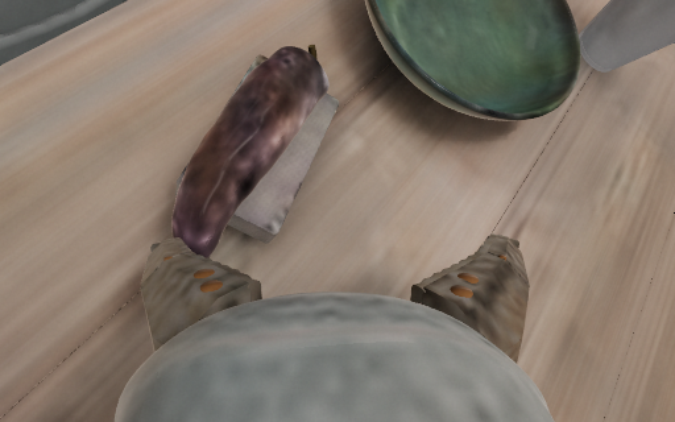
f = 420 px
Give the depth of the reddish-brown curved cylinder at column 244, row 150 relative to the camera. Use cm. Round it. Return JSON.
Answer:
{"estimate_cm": 21}
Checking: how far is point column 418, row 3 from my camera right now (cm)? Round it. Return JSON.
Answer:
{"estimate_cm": 37}
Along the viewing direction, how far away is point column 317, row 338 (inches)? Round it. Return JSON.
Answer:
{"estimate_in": 3}
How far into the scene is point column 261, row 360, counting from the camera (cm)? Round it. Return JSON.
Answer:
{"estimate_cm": 7}
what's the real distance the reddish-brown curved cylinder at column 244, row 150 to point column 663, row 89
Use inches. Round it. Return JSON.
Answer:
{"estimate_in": 20}
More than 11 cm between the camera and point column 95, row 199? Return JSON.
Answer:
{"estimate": true}
